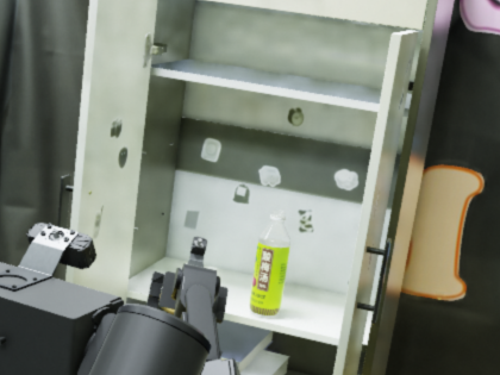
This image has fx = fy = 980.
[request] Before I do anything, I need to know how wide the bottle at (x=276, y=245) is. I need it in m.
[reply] The span of the bottle at (x=276, y=245) from edge to edge is 0.06 m.
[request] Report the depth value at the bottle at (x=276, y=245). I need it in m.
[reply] The image puts the bottle at (x=276, y=245) at a depth of 1.85 m.
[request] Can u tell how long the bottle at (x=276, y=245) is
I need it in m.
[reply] Physically, the bottle at (x=276, y=245) is about 0.21 m in length.
